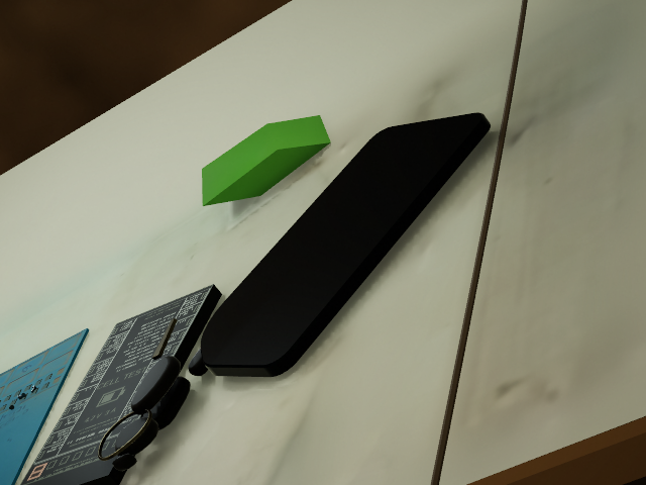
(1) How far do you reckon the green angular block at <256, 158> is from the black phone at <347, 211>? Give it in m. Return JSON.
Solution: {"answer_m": 0.153}
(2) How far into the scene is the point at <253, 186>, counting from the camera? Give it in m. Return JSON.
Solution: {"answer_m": 0.915}
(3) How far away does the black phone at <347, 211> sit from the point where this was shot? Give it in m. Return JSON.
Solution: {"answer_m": 0.780}
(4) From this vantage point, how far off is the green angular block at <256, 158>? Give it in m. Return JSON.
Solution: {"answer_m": 0.919}
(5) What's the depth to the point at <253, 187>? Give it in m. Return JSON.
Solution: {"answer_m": 0.915}
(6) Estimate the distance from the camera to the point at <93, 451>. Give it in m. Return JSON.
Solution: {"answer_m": 0.756}
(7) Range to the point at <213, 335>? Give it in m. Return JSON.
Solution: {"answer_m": 0.762}
